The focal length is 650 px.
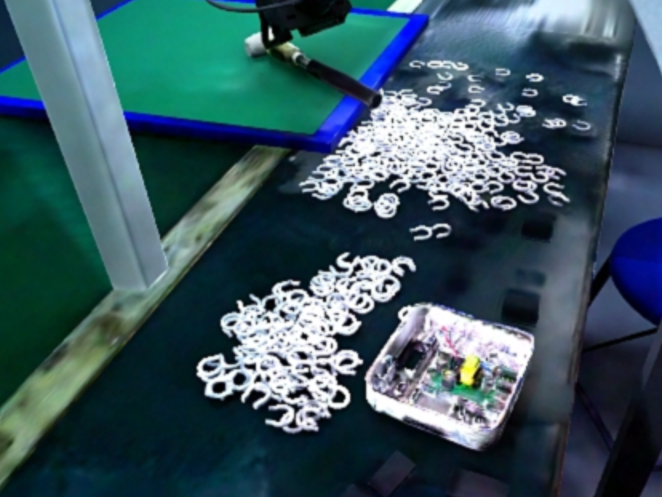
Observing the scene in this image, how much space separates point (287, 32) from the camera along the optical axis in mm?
802

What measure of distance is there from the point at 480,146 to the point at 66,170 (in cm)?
47.1

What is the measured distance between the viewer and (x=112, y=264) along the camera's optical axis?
565mm

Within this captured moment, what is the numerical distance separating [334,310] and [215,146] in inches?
12.97

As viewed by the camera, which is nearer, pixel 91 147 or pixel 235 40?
pixel 91 147

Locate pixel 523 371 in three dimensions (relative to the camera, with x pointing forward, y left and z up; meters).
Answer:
(0.455, -0.138, -0.088)

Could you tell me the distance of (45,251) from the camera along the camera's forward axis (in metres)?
0.642

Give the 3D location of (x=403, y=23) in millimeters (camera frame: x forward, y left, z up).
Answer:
(1014, -113, 346)

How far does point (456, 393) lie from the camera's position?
460 mm

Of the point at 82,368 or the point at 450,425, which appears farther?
the point at 82,368

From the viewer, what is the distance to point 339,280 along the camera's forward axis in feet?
1.874

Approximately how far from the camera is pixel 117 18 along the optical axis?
108.2cm

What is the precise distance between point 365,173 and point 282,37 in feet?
0.759

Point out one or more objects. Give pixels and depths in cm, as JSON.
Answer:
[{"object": "white housing", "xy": [470, 349], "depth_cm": 50.3}, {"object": "hammer", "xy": [253, 43], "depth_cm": 91.7}, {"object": "light grey post", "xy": [87, 133], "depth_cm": 48.6}]

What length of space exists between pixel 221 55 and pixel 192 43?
6.6 centimetres

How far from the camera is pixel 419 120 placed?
0.799m

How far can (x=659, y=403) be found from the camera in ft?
2.230

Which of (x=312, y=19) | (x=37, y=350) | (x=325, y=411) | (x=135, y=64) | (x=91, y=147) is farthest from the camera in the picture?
(x=135, y=64)
